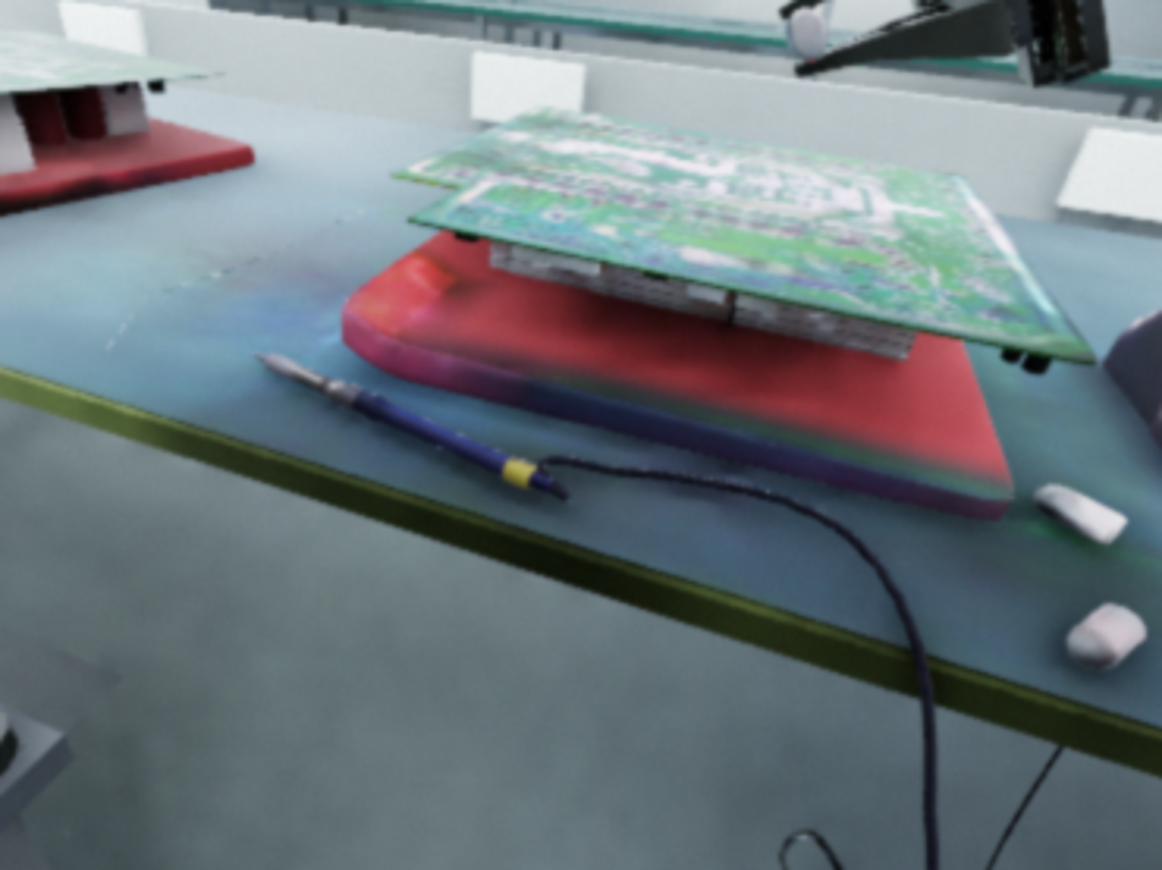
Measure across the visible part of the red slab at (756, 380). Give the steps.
True size: about 36.0 cm
Edges: (358, 289), (995, 436)
Apparent size = sqrt((995 - 358)^2 + (436 - 289)^2) = 654 px
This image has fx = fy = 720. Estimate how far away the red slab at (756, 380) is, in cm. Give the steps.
Distance from the camera = focal length * true size / apparent size = 720 * 36.0 / 654 = 39.6 cm
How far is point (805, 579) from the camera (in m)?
0.30
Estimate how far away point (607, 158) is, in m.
0.51
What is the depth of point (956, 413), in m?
0.39
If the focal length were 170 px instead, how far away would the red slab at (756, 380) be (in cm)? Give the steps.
Distance from the camera = focal length * true size / apparent size = 170 * 36.0 / 654 = 9.4 cm
